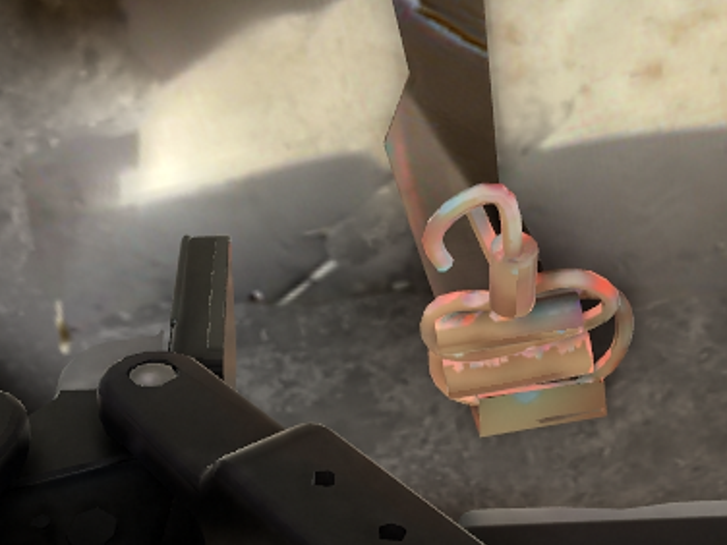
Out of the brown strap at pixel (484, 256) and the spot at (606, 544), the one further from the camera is the brown strap at pixel (484, 256).
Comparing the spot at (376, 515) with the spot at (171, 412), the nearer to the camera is the spot at (376, 515).
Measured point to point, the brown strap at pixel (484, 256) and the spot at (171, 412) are 28.5 centimeters apart.
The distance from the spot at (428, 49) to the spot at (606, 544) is 26.8 centimeters.
